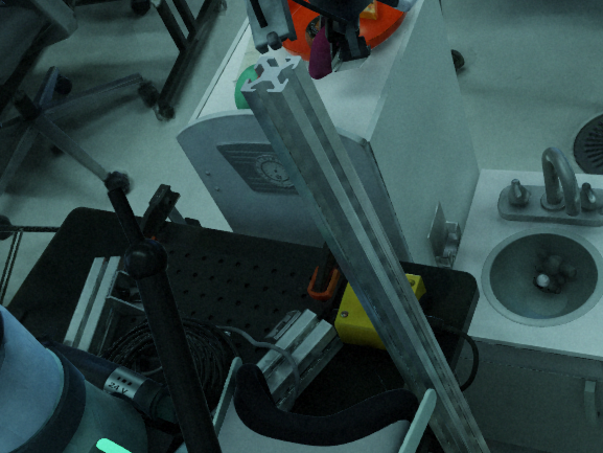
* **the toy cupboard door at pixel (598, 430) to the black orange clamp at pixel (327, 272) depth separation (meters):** 0.3
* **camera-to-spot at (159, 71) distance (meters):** 2.6
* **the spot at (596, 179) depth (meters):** 1.2
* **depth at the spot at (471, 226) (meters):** 1.3
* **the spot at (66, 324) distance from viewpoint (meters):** 1.0
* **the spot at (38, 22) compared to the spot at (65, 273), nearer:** spot at (65, 273)
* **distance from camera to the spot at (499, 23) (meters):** 2.2
